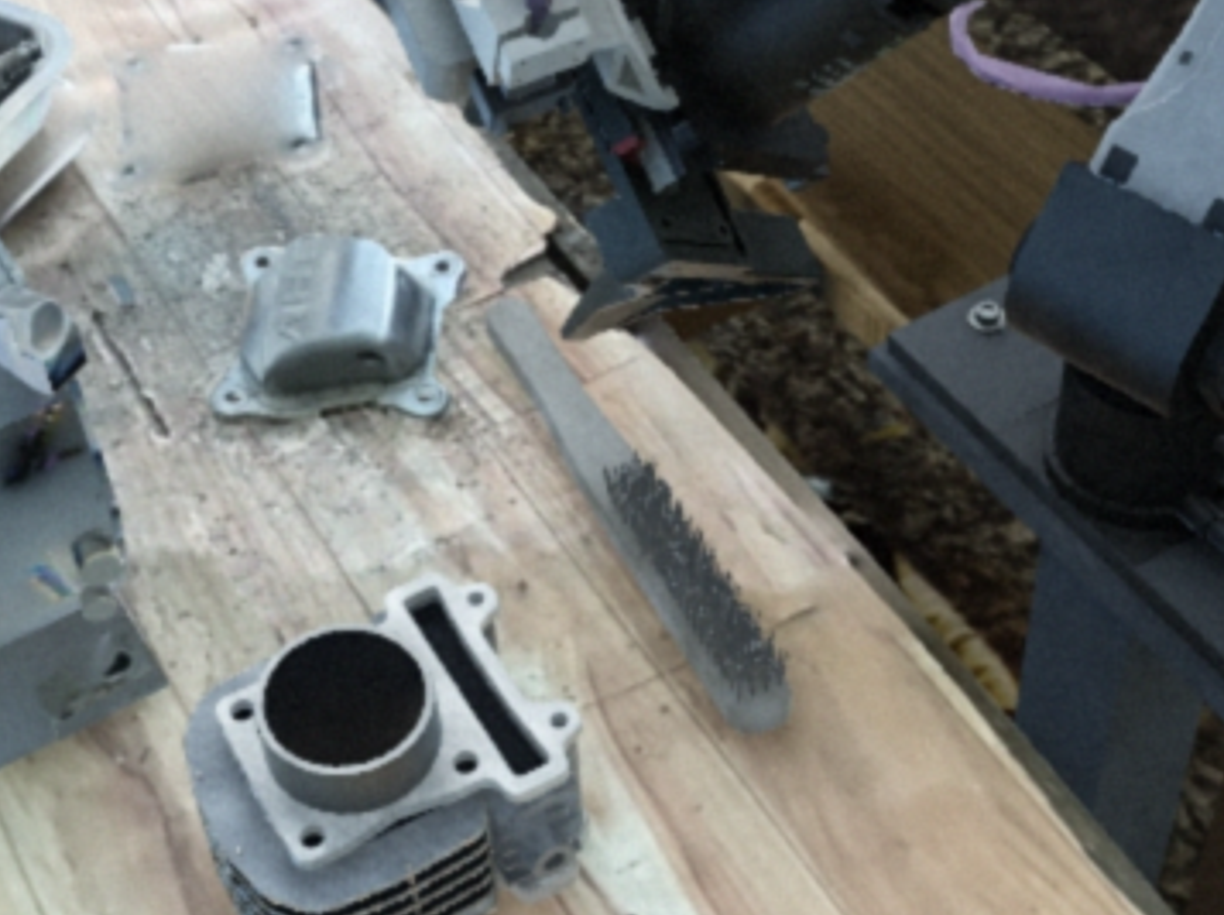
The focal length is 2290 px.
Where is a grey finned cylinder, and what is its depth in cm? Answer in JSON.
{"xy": [413, 752], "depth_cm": 73.4}
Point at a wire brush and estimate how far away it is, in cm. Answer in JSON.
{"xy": [663, 550], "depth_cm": 86.1}
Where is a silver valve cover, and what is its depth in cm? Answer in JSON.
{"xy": [306, 344], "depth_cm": 95.2}
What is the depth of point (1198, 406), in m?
0.786
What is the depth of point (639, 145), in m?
0.574
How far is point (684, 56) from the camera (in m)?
0.590
